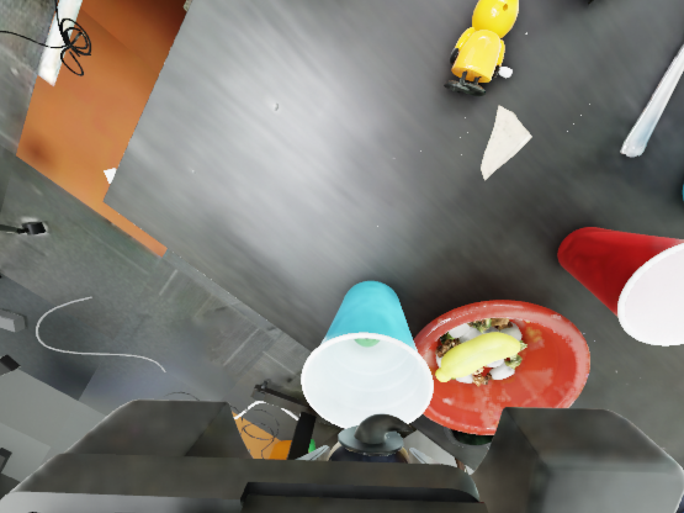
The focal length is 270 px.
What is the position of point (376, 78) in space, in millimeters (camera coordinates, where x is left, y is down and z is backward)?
(-30, -145, -224)

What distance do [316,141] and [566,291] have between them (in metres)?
0.29

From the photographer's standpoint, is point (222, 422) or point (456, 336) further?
point (456, 336)

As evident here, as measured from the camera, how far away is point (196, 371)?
1.43m

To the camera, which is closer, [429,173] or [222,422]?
[222,422]

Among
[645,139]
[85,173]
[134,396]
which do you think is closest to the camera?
[645,139]

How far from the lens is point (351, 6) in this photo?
21.1cm

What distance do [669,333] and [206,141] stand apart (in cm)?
40.1

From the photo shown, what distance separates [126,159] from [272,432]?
1.68m

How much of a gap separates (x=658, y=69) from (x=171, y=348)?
1725 millimetres

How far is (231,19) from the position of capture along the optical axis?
8.93 inches

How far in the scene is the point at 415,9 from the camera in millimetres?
205

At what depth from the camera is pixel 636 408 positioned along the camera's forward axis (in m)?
0.30

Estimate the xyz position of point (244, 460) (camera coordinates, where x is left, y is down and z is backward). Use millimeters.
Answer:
(13, 27, -36)

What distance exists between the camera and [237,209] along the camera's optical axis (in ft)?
0.93

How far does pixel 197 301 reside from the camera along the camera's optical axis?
4.136 feet

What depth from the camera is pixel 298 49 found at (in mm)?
226
